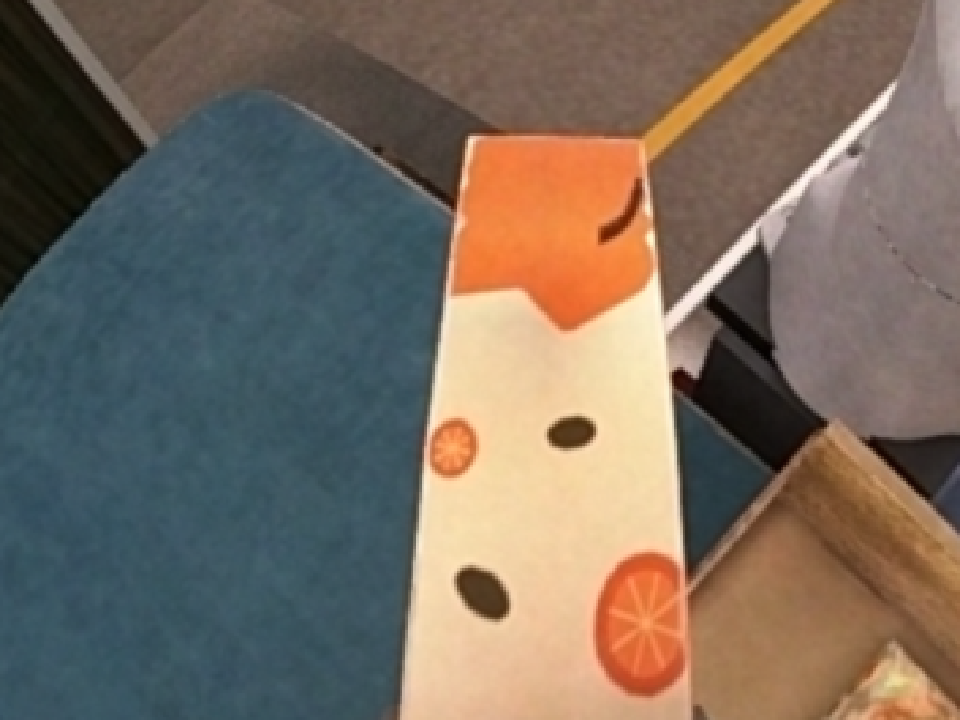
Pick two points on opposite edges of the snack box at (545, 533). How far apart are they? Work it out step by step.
True span ≈ 5.1 cm
Endpoints: (416, 533), (682, 533)
Span in pixels = 682 - 416 = 266 px
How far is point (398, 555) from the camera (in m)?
0.438
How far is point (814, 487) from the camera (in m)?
0.378
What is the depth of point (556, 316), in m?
0.184
